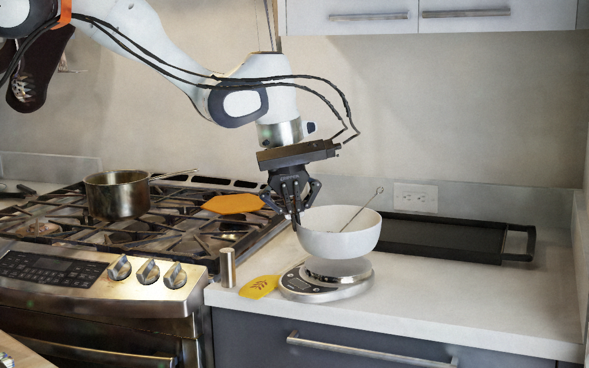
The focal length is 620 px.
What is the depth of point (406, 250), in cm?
143.8
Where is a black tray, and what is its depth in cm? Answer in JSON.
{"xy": [400, 239], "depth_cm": 150.2}
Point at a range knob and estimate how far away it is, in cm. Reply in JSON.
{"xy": [179, 276], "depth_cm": 127.6}
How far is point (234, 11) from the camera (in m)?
1.815
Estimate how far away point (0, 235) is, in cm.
153.9
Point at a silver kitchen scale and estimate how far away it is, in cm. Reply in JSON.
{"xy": [302, 286], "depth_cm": 123.3}
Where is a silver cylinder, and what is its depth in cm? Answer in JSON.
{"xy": [226, 262], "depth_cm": 127.4}
